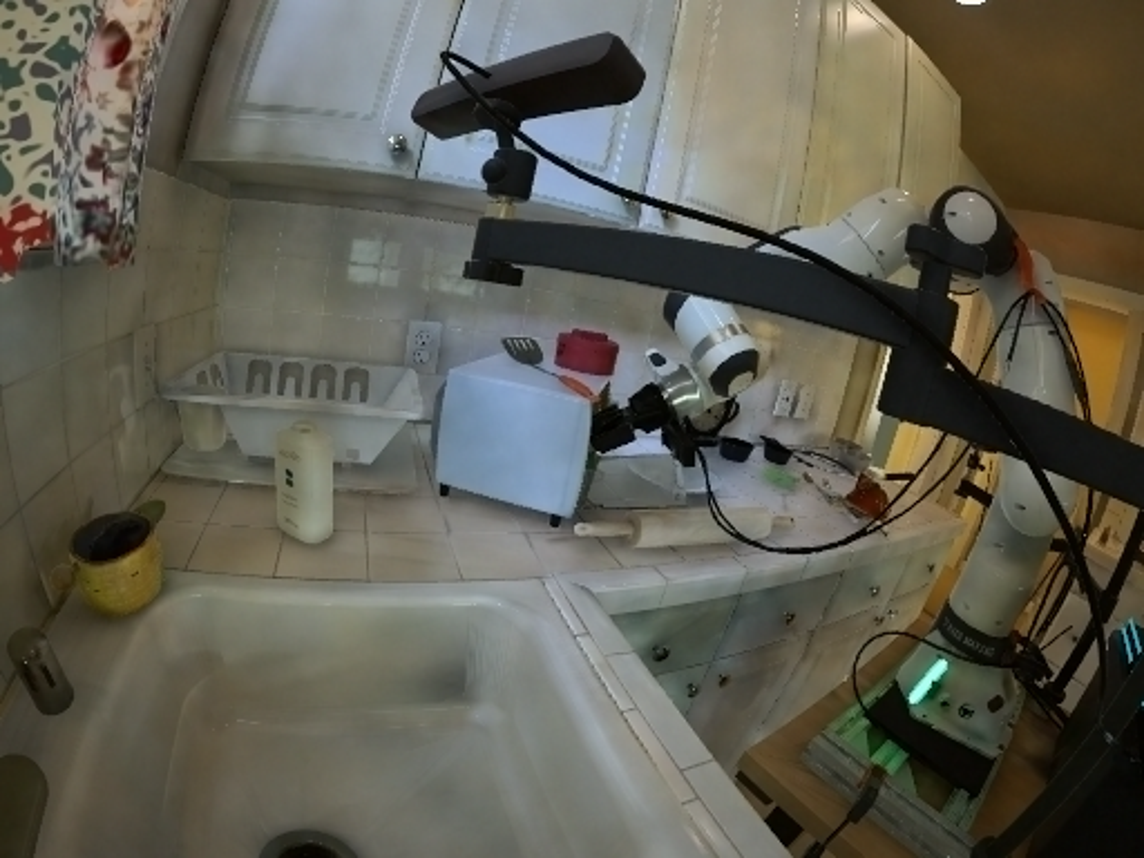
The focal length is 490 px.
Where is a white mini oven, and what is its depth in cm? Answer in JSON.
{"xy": [485, 403], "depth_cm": 69.7}
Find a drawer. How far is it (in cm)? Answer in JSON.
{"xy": [872, 586], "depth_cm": 96.0}
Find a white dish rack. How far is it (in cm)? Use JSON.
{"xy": [197, 407], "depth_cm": 59.5}
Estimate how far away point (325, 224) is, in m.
0.860
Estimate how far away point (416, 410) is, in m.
0.730
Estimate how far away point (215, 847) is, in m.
0.269
